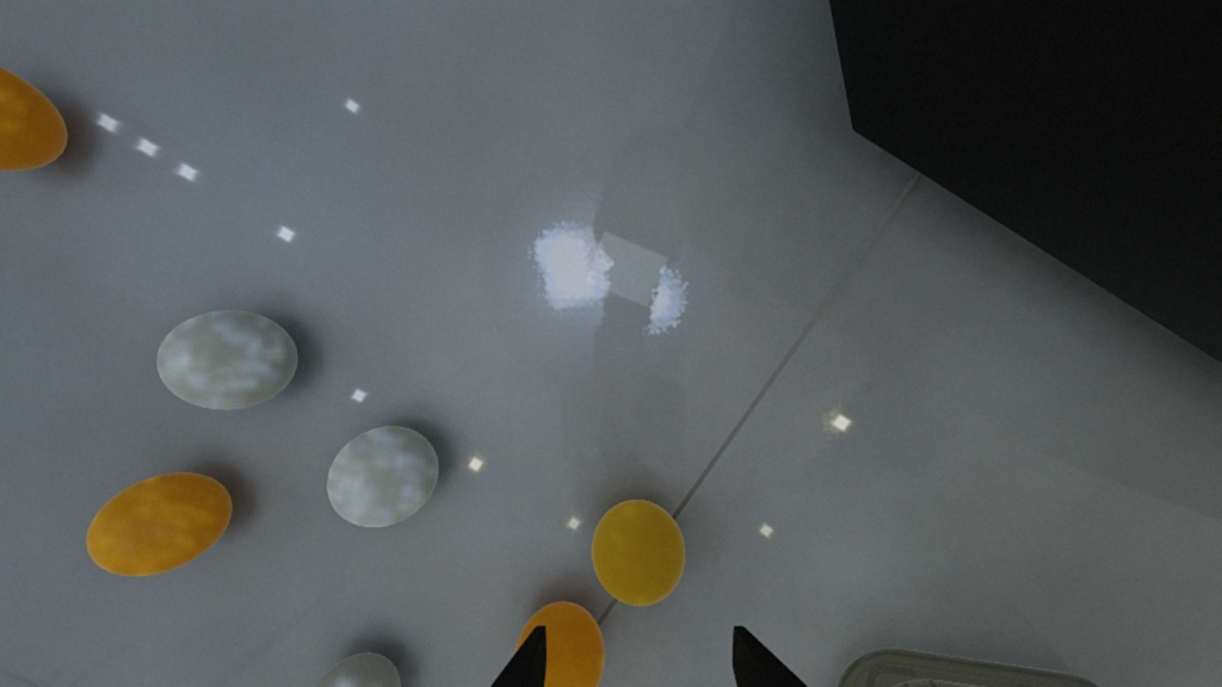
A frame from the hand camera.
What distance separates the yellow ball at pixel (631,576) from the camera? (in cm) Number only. 14.5
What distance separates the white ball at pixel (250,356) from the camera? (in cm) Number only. 14.5
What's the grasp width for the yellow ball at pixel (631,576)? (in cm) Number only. 3.8
